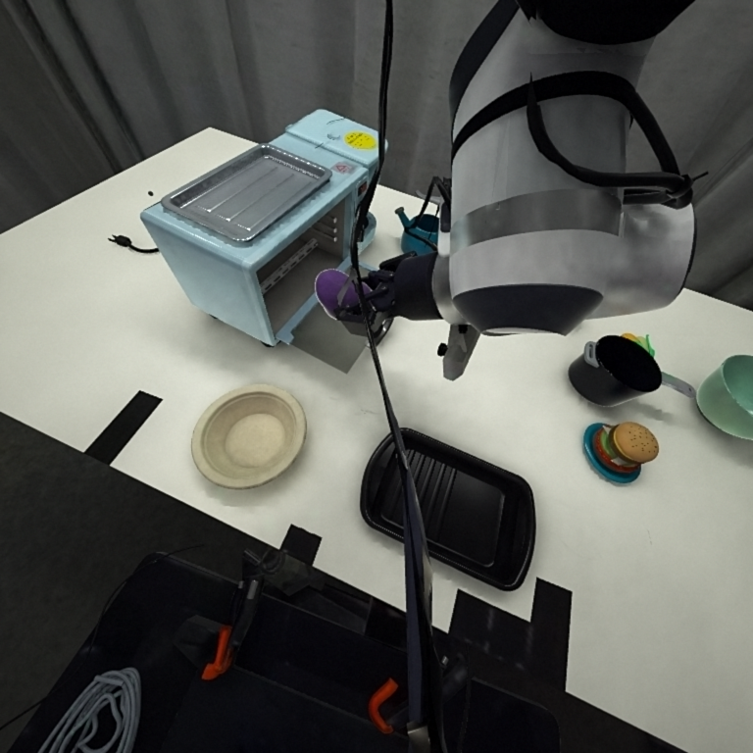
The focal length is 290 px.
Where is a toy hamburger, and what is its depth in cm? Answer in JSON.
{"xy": [628, 450], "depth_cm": 45.8}
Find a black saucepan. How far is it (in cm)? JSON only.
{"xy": [607, 374], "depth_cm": 50.4}
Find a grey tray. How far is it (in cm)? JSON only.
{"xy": [259, 182], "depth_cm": 46.5}
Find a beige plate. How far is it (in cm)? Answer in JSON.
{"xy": [228, 436], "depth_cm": 45.8}
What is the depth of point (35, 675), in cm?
85.2
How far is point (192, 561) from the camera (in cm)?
102.2
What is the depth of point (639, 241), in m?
0.167
